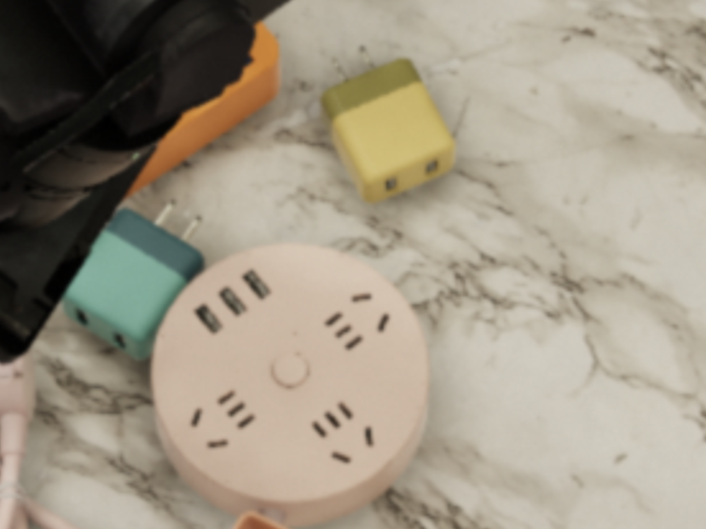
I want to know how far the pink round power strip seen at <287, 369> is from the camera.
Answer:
1.3 metres.
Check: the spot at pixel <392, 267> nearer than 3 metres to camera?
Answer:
Yes.
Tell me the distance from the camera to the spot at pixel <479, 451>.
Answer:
1.4 metres.
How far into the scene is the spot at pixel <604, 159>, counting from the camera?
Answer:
1.4 metres.
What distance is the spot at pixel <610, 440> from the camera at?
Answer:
1.4 metres.
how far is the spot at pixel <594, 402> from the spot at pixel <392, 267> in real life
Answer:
0.1 metres.
